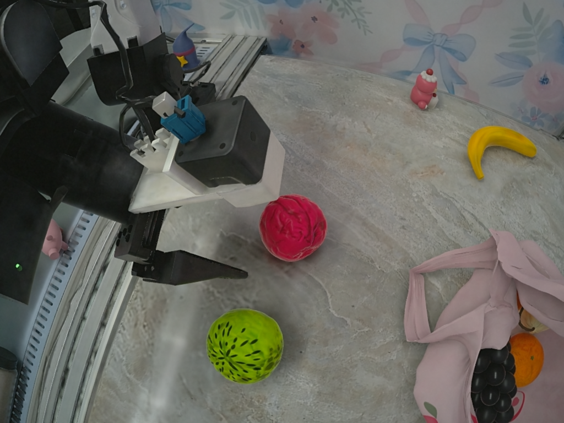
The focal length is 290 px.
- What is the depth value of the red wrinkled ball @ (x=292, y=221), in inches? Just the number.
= 9.9
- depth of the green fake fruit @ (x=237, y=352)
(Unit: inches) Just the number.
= 7.8
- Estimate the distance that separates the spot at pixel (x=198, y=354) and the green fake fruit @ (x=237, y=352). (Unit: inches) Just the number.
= 3.2
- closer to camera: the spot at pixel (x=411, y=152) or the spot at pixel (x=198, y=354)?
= spot at pixel (x=198, y=354)
